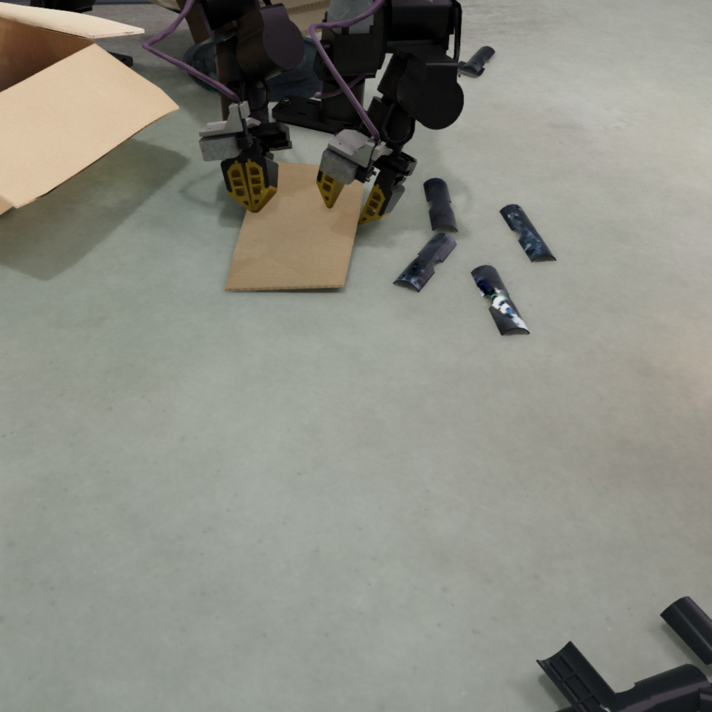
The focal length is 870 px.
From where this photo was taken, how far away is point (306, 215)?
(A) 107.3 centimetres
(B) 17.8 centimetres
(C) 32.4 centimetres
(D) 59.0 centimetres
A
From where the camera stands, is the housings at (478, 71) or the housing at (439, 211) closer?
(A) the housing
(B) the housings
A
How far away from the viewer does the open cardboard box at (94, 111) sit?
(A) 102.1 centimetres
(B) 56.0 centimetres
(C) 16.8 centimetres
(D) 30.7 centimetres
A
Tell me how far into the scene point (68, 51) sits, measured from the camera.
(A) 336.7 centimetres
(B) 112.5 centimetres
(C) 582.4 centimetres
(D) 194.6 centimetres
B
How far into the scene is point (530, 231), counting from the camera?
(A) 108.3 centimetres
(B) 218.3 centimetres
A
